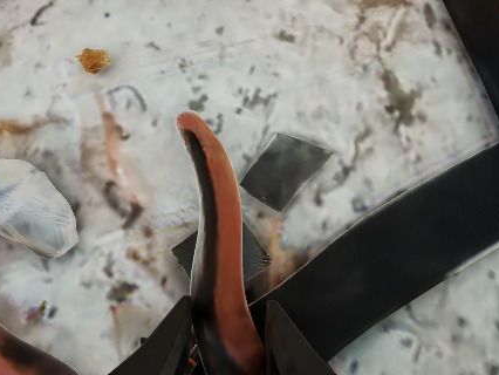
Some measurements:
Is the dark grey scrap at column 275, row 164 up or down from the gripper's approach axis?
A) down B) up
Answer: B)
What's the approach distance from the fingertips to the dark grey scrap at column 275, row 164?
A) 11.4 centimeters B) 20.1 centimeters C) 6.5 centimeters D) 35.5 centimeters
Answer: C)
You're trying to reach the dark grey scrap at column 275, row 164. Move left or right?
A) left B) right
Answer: B)
